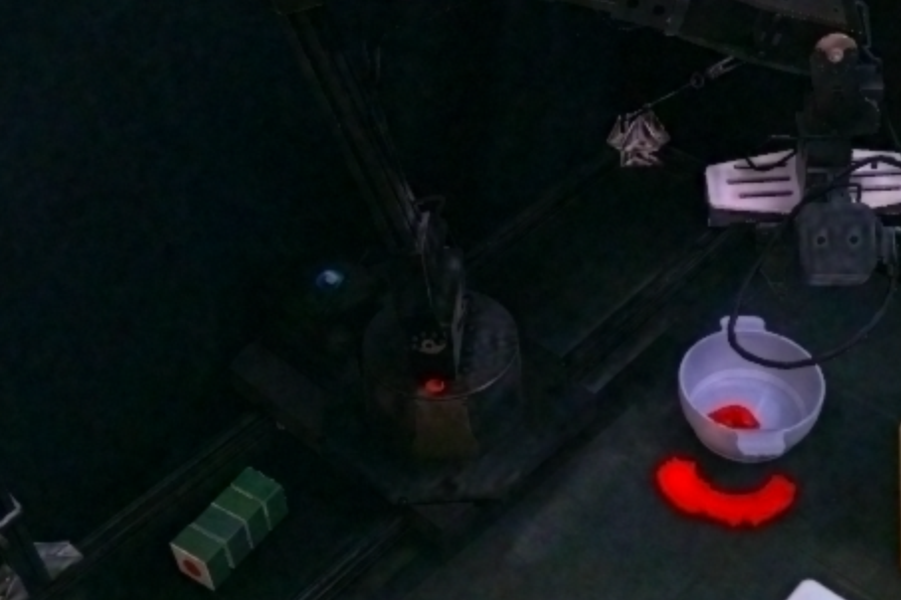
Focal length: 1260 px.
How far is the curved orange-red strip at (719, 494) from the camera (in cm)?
98.5
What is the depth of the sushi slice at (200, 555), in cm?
97.4
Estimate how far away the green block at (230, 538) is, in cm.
99.1
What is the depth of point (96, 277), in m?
0.886
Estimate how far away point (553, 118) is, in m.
1.233
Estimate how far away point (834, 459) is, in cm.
104.5
